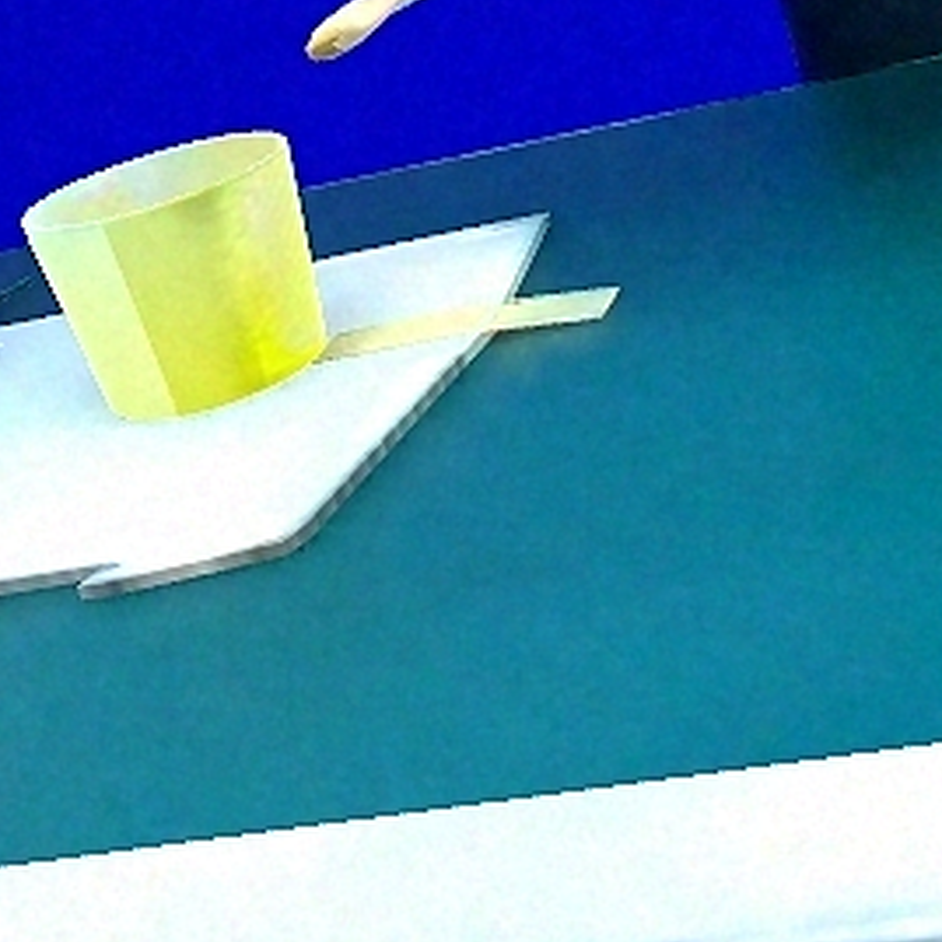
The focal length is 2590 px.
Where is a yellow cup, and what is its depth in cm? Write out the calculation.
Location: (166, 285)
Edges: (67, 320), (308, 240)
Size in pixels = √((308 - 67)² + (320 - 240)²) = 254 px
Physical size ≈ 5.6 cm
Distance = focal length · physical size / size in pixels = 2590 · 5.6 / 254 = 57.1 cm
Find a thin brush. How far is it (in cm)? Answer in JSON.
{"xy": [355, 22], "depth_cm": 40.0}
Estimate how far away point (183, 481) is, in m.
0.530
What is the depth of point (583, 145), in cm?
73.6
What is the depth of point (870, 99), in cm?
69.6
